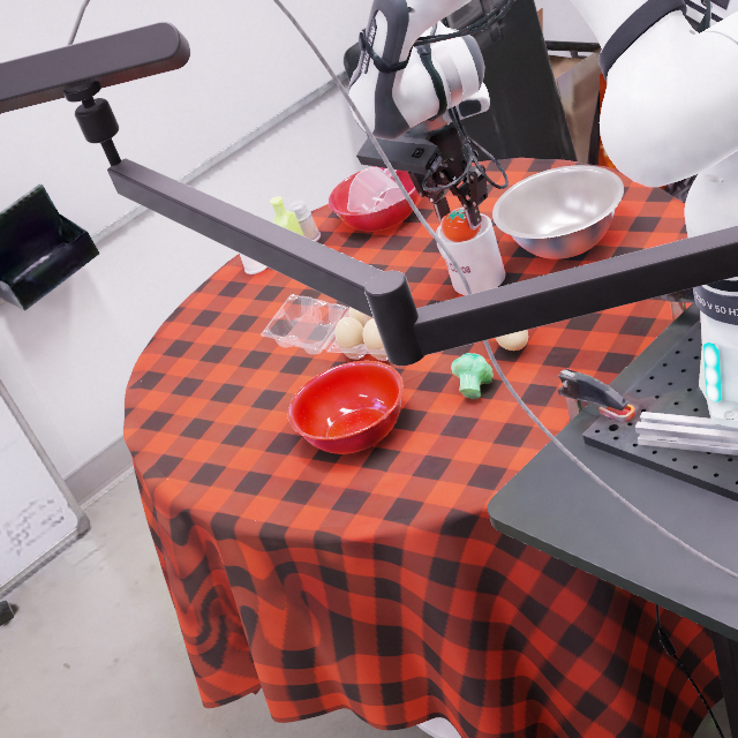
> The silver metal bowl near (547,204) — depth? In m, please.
2.08 m
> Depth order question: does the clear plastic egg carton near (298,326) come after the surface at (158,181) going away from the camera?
yep
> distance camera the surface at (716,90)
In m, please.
1.14 m
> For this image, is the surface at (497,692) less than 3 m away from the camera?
yep
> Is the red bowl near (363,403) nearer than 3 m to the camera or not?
yep
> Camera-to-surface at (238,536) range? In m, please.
1.73 m
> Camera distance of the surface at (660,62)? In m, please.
1.15 m
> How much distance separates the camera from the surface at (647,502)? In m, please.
1.36 m
